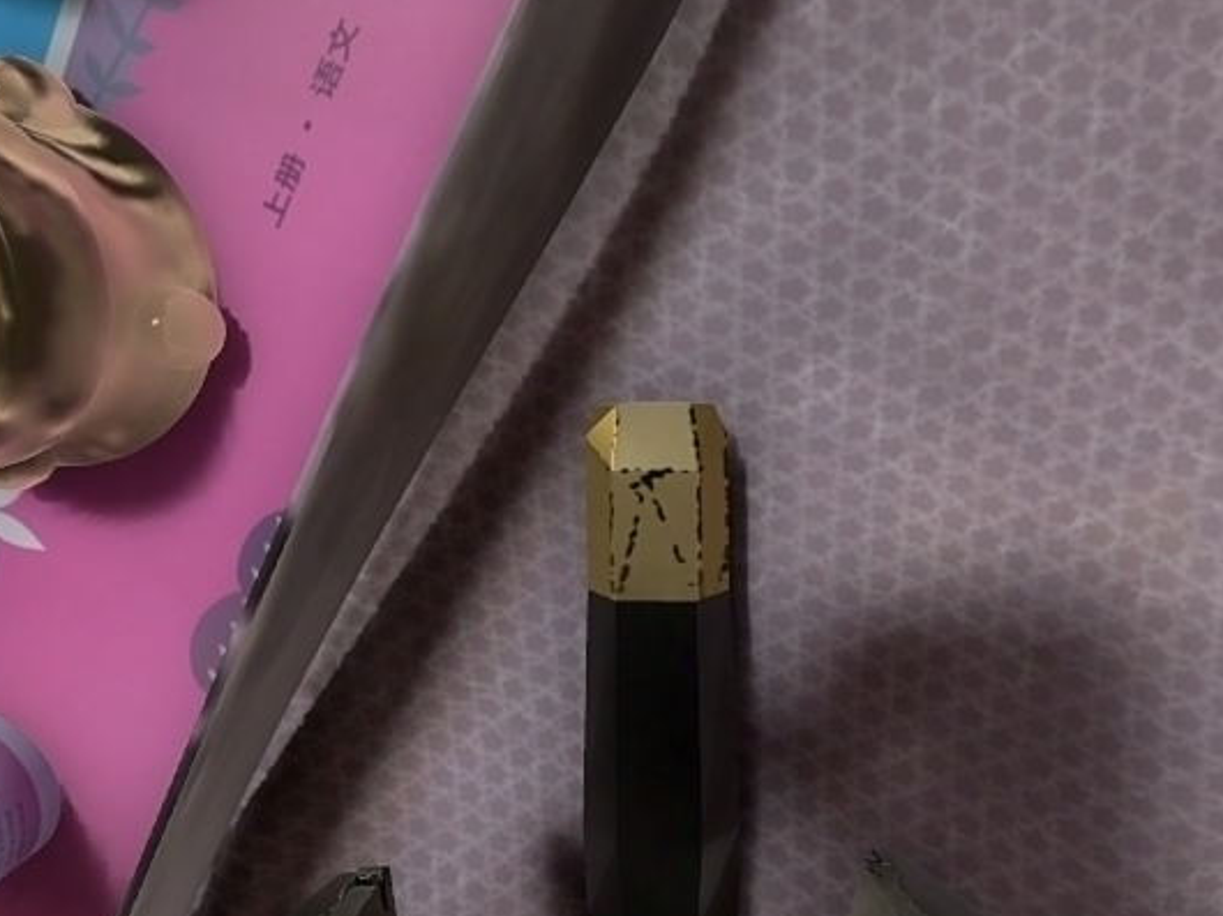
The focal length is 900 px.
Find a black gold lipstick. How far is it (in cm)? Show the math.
Position in the image: (658, 910)
Edges: (584, 767), (737, 767)
Apparent size = 737 - 584 = 153 px
Physical size ≈ 2.2 cm
Distance from the camera = focal length × physical size / apparent size = 900 × 2.2 / 153 = 12.9 cm
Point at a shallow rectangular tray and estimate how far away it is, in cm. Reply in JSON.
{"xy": [598, 31], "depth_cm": 9.2}
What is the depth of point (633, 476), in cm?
11.4
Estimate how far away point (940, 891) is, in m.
0.082
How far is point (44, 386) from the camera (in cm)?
9.4
